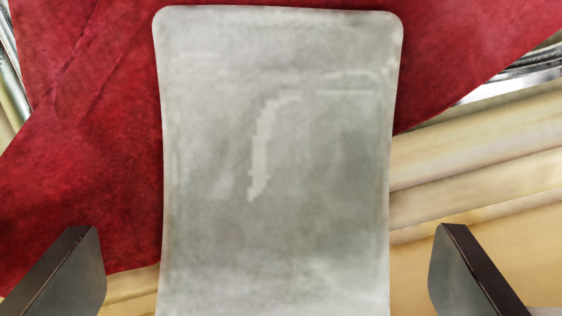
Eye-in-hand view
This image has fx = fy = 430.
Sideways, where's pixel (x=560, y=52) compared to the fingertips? 4.1 inches to the right
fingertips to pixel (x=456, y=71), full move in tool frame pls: 2.4 inches to the right / 1.5 inches up / 1.4 inches forward
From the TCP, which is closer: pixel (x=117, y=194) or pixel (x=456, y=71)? pixel (x=117, y=194)
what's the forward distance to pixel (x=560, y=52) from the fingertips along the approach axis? 2.0 inches
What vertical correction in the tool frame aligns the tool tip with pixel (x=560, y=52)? 1.7 inches up
